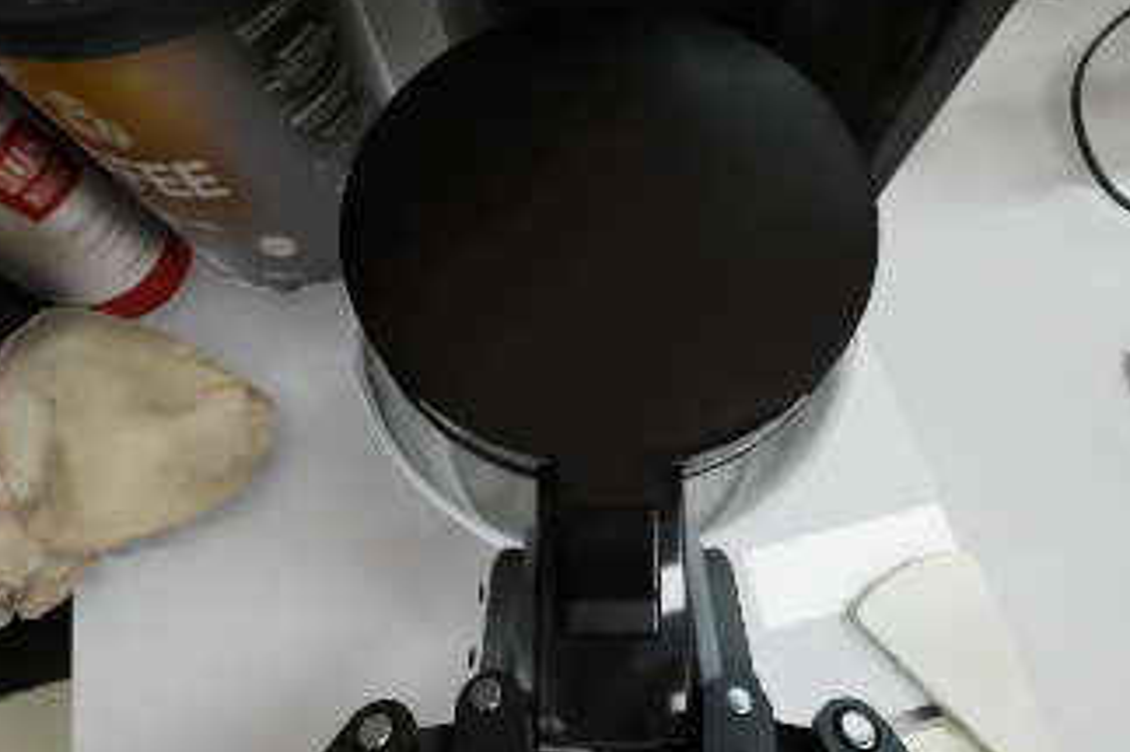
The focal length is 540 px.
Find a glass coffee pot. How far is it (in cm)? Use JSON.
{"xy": [592, 362], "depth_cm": 10.7}
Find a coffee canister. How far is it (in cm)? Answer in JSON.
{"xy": [236, 159], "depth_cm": 25.2}
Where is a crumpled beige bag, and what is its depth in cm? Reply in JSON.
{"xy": [113, 400], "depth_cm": 26.4}
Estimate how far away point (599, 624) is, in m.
0.09
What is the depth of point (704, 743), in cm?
9.0
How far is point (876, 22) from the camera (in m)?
0.24
